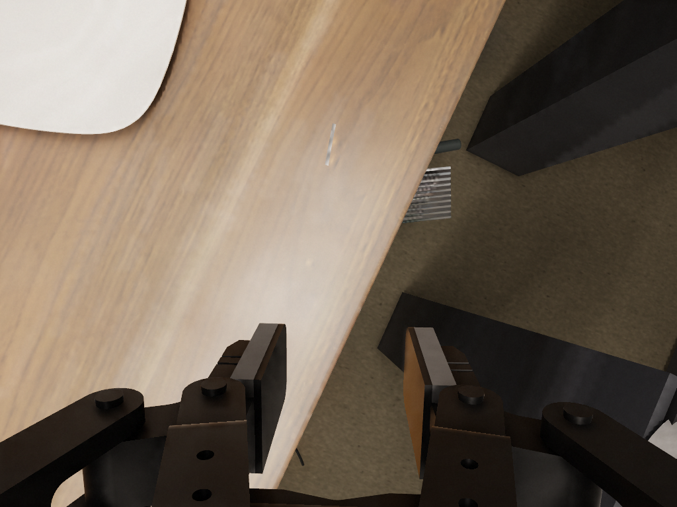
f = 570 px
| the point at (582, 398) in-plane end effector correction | 20.6 cm to the right, 18.1 cm down |
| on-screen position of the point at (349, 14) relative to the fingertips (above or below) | Above |
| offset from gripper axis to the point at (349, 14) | 0.3 cm to the left, 13.4 cm up |
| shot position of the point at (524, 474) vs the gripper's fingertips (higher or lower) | Lower |
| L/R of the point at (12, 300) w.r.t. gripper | Left |
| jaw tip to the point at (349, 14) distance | 31.6 cm |
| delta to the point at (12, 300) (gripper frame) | 22.1 cm to the left, 5.2 cm down, 21.0 cm forward |
